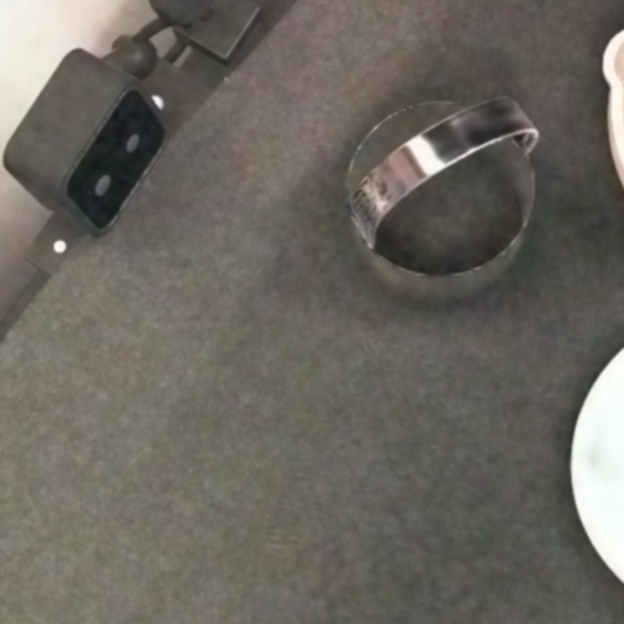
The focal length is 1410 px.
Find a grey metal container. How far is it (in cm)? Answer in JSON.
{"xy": [497, 134], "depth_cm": 39.1}
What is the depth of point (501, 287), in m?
0.460
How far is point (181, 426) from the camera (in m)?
0.476
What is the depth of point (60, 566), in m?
0.480
